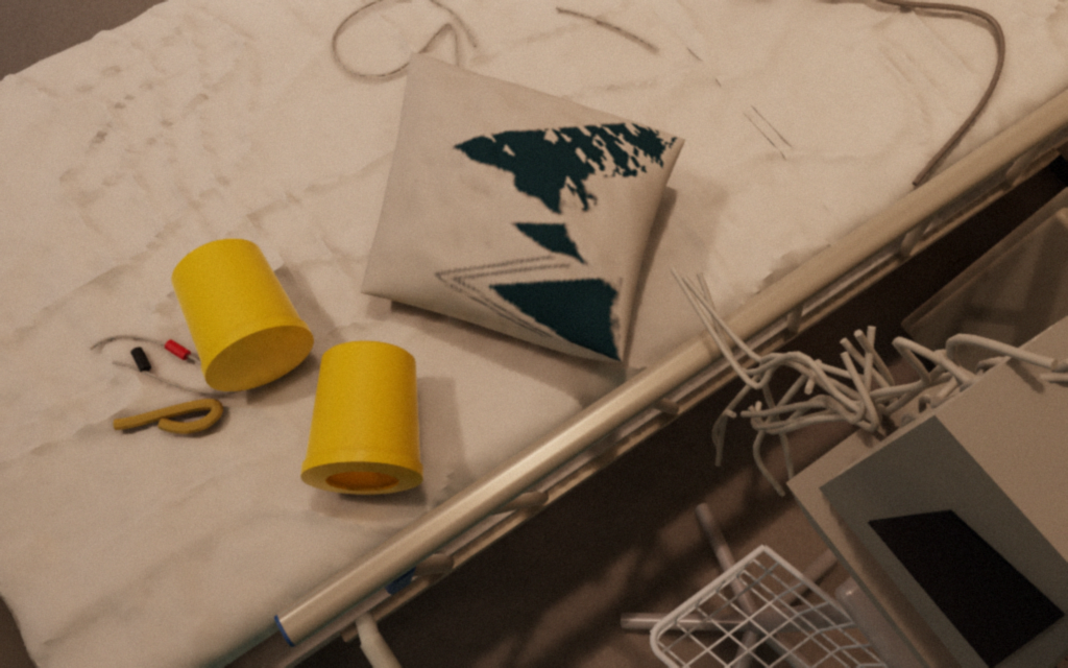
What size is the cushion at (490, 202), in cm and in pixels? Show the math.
Actual size ≈ 32.6 cm
Edges: (389, 172), (645, 248)
Size in the image = √((645 − 389)² + (248 − 172)²) = 267 px
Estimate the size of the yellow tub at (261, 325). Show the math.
Actual size ≈ 17.7 cm
Edges: (203, 245), (271, 381)
Size in the image = √((271 − 203)² + (381 − 245)²) = 152 px
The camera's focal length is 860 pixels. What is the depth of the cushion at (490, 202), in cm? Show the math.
Distance from the camera = focal length × actual size / size in the image = 860 × 32.6 / 267 = 105.0 cm
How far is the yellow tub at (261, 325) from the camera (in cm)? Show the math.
Distance from the camera = focal length × actual size / size in the image = 860 × 17.7 / 152 = 100.1 cm
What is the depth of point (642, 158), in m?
1.006
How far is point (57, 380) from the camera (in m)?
1.042
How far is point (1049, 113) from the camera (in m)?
1.039
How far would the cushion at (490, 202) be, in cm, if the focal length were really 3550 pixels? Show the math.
Distance from the camera = focal length × actual size / size in the image = 3550 × 32.6 / 267 = 433.4 cm
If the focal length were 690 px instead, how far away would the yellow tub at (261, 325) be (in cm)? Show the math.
Distance from the camera = focal length × actual size / size in the image = 690 × 17.7 / 152 = 80.3 cm
